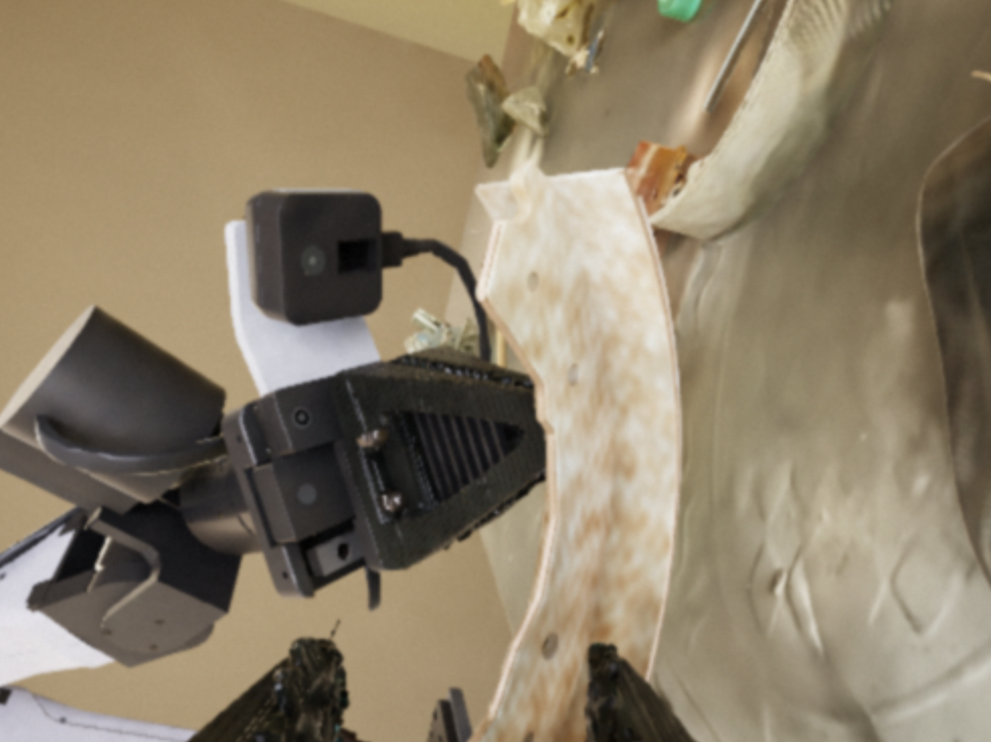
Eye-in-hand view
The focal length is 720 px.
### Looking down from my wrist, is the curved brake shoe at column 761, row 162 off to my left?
No

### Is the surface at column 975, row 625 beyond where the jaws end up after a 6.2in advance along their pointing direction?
No

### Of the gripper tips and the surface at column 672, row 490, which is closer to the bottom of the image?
The gripper tips

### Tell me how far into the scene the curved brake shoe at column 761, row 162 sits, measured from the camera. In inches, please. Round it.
12

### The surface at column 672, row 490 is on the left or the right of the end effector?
right

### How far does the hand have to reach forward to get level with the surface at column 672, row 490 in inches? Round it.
4

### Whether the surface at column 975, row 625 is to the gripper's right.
Yes

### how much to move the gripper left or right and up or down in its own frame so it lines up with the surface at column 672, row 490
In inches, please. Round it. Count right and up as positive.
(2, -1)

